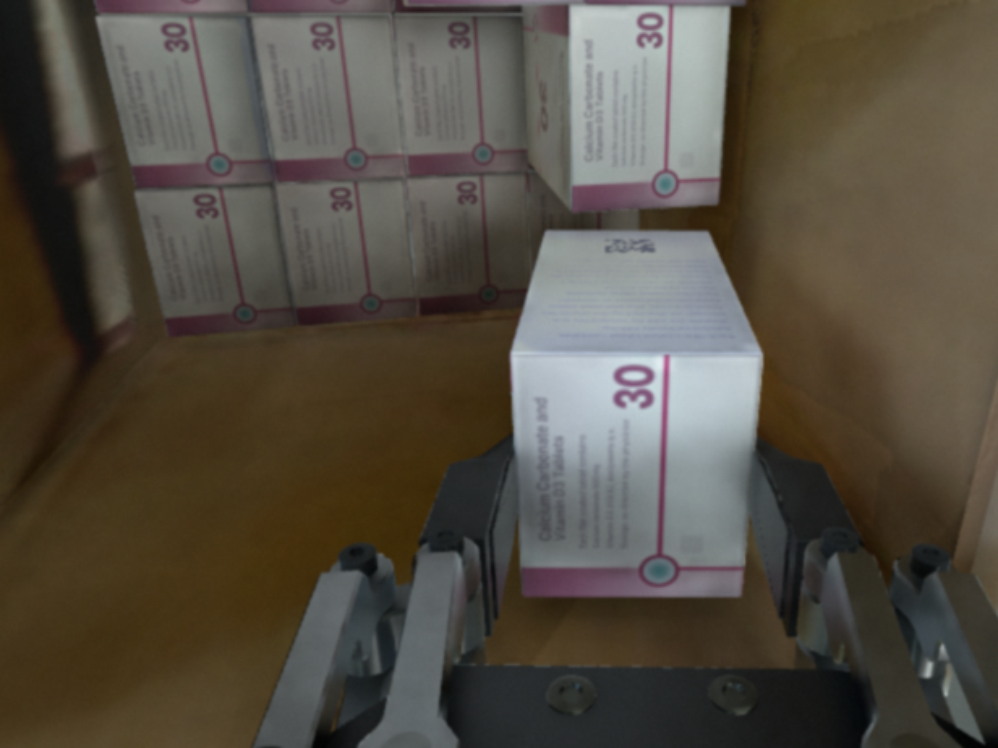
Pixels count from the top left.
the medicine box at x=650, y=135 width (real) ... 2.4 inches
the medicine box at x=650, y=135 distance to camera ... 9.8 inches
